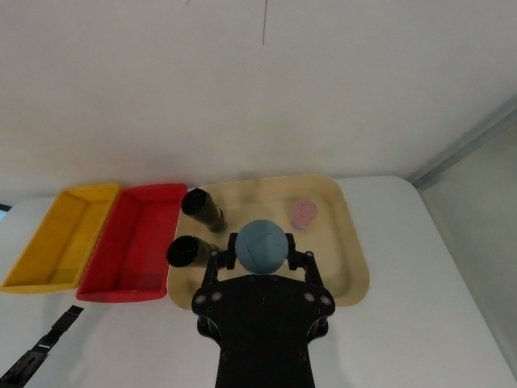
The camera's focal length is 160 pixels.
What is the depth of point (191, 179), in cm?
44.5
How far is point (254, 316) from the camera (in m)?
0.093
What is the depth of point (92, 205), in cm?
48.3
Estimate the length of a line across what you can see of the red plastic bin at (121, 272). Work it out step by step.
Actual span ≈ 25.1 cm
Opposite edges: (119, 302), (144, 185)
Span in the image = √((144 - 119)² + (302 - 185)²) = 120 px
